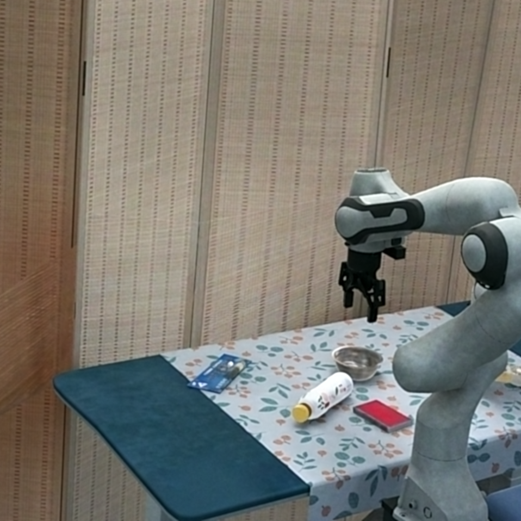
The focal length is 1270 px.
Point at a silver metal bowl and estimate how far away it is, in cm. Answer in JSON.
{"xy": [364, 367], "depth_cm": 315.9}
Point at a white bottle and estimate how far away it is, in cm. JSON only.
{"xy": [337, 390], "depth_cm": 303.2}
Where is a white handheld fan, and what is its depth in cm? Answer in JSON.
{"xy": [518, 379], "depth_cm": 323.4}
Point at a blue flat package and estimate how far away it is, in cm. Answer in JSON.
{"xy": [223, 371], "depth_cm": 317.7}
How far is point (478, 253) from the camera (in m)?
2.259
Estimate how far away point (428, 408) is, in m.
2.546
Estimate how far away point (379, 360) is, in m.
3.230
